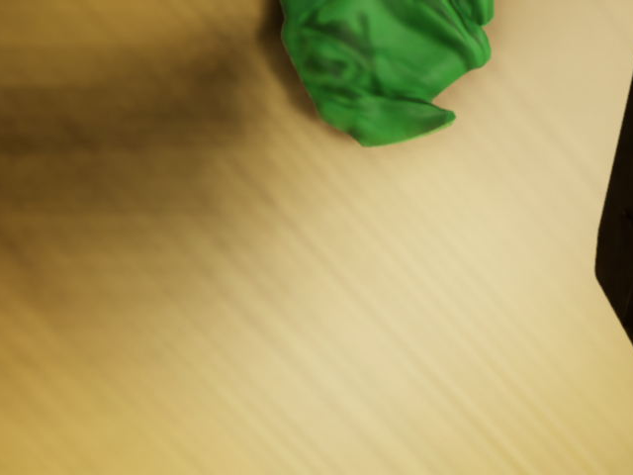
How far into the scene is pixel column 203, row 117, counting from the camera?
About 7.0 inches

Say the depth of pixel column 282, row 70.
About 6.9 inches

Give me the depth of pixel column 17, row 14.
About 6.7 inches

